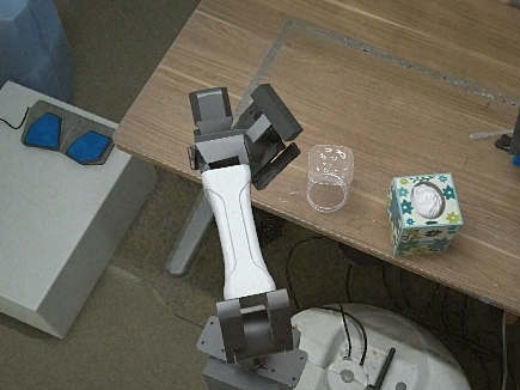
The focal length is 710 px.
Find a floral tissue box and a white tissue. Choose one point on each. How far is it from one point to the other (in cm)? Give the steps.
Floral tissue box: at (410, 225), depth ≈ 129.0 cm
White tissue: at (427, 200), depth ≈ 130.4 cm
Offset in the image plane ≈ 5.7 cm
Depth offset = 130.4 - 129.0 = 1.4 cm
Distance = √(offset in the image plane² + depth offset²) = √(5.7² + 1.4²) = 5.9 cm
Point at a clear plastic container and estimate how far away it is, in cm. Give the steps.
Position in the image: (334, 180)
Edges: (306, 175), (351, 181)
Size in pixels = √((351 - 306)² + (181 - 175)²) = 45 px
Actual size ≈ 8.8 cm
Distance from the camera = focal length · actual size / size in pixels = 710 · 8.8 / 45 = 138.8 cm
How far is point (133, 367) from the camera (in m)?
2.147
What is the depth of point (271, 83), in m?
1.567
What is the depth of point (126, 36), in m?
2.666
